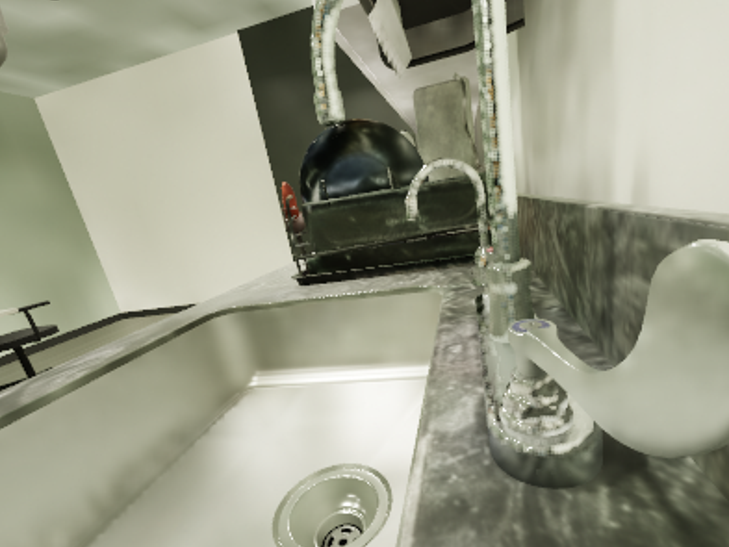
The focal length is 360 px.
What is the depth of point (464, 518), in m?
0.147
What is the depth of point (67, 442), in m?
0.376
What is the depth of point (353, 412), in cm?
50.4
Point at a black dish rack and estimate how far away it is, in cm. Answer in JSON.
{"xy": [377, 216], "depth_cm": 62.8}
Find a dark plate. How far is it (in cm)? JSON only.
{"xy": [349, 145], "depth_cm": 58.6}
